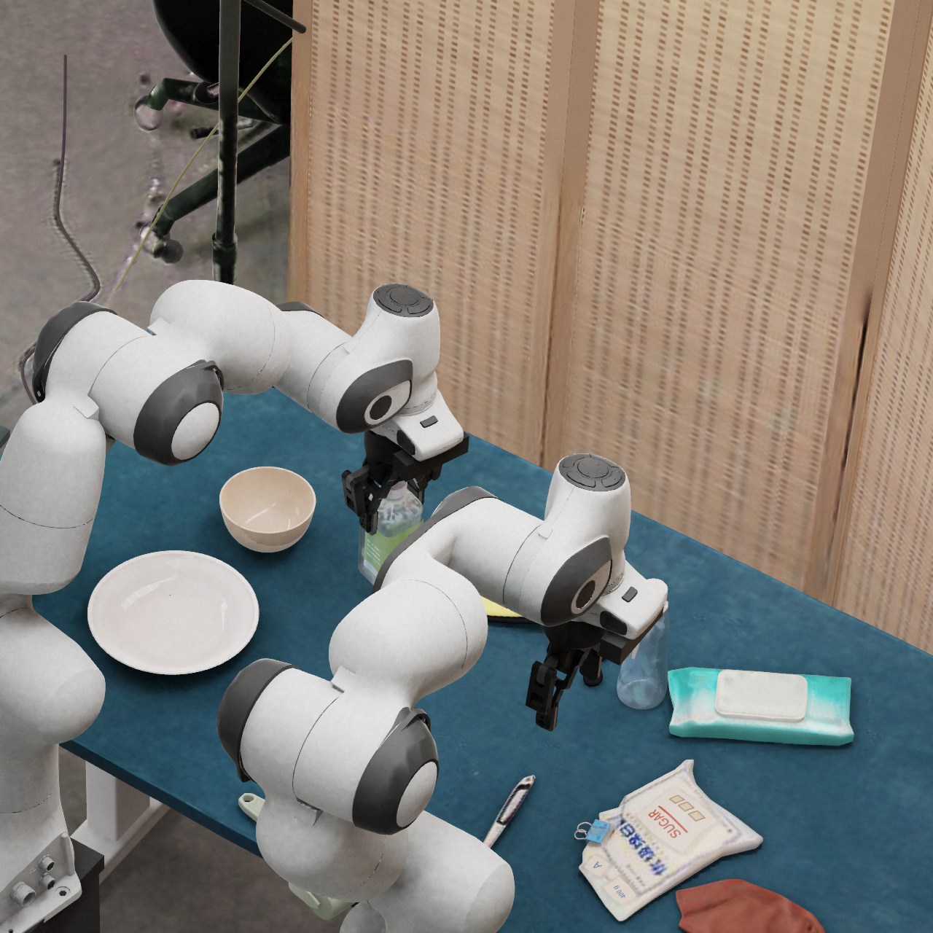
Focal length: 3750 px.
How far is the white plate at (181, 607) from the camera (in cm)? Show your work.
Physical span ≈ 20.3 cm
Edges: (87, 612), (258, 612)
Span in the image = 258 − 87 = 171 px
Distance = focal length × physical span / span in the image = 3750 × 20.3 / 171 = 445.2 cm
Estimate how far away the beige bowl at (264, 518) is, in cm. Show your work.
Physical span ≈ 11.4 cm
Edges: (221, 509), (314, 509)
Span in the image = 314 − 221 = 93 px
Distance = focal length × physical span / span in the image = 3750 × 11.4 / 93 = 459.7 cm
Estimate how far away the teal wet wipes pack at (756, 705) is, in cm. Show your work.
Physical span ≈ 21.1 cm
Edges: (671, 700), (849, 712)
Span in the image = √((849 − 671)² + (712 − 700)²) = 178 px
Distance = focal length × physical span / span in the image = 3750 × 21.1 / 178 = 444.5 cm
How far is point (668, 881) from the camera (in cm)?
421.6
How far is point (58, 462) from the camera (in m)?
3.793
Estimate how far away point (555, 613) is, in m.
3.751
